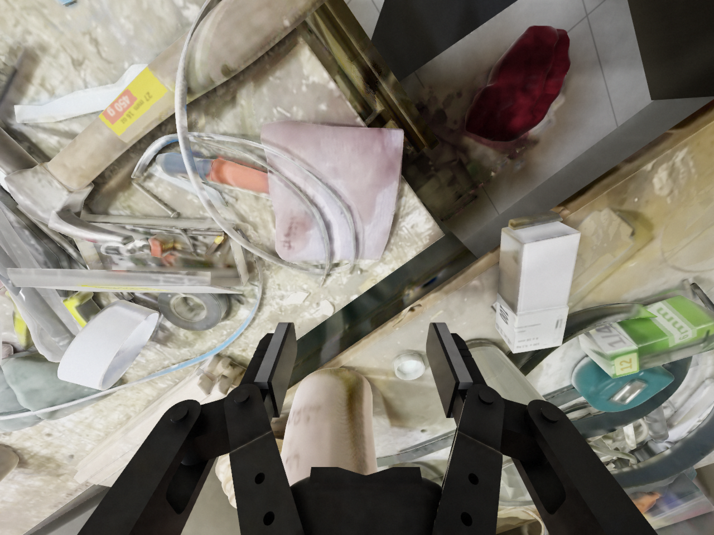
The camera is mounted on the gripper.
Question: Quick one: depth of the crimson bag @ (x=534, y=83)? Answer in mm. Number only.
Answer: 761

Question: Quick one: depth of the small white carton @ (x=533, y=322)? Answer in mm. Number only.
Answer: 202

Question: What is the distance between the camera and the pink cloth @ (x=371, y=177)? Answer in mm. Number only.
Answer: 226

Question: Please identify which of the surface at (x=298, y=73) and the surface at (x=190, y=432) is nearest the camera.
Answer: surface at (x=190, y=432)

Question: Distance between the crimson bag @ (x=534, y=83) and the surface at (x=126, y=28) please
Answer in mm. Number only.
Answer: 960

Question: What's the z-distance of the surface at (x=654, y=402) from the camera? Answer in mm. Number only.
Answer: 269

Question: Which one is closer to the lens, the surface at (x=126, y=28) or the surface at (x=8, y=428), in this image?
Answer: surface at (x=126, y=28)

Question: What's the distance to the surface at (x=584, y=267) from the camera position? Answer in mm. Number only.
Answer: 217

